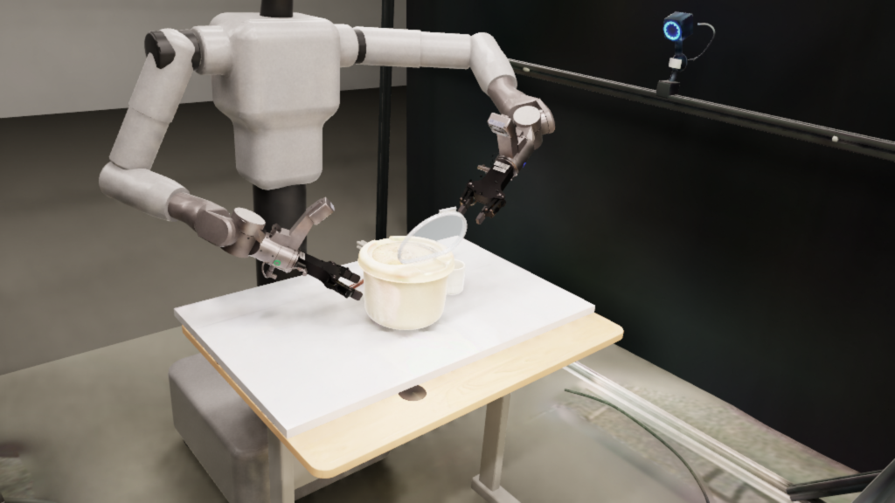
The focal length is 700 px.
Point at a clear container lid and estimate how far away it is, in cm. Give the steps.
Position in the image: (437, 259)
Endpoints: (370, 275), (465, 232)
Apparent size = √((465 - 370)² + (275 - 232)²) = 104 px
Actual size ≈ 21.2 cm
Distance = focal length · actual size / apparent size = 700 · 21.2 / 104 = 142.7 cm
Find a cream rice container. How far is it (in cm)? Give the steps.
Position in the image: (382, 301)
Endpoints: (364, 300), (444, 303)
Apparent size = √((444 - 364)² + (303 - 300)²) = 80 px
Actual size ≈ 16.9 cm
Distance = focal length · actual size / apparent size = 700 · 16.9 / 80 = 147.9 cm
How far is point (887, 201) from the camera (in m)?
1.882
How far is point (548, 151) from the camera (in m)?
2.803
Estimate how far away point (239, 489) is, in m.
1.728
